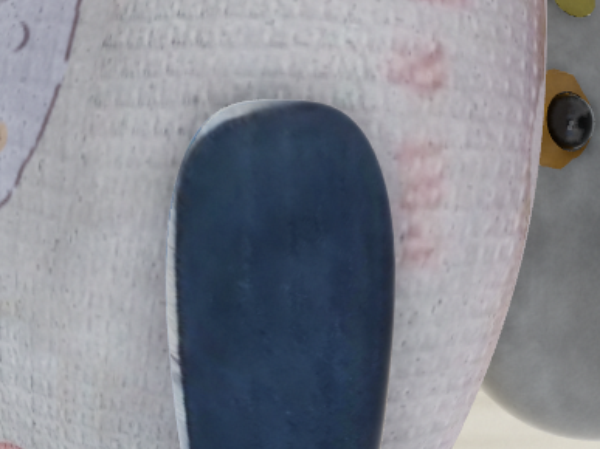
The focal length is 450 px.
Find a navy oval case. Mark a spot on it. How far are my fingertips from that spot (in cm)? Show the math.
Where the fingertips would meet: at (272, 447), depth ≈ 10.7 cm
Navy oval case: at (261, 251), depth ≈ 11.3 cm
Ahead = object depth - fingertip depth = 11.3 - 10.7 = 0.6 cm
Right of the fingertips ≈ -0.3 cm
Down from the fingertips ≈ -5.2 cm
Total distance = √(ahead² + right² + down²) = √(0.6² + (-0.3)² + (-5.2)²) = 5.2 cm
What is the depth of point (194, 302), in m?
0.12
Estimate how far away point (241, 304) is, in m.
0.11
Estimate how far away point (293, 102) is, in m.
0.12
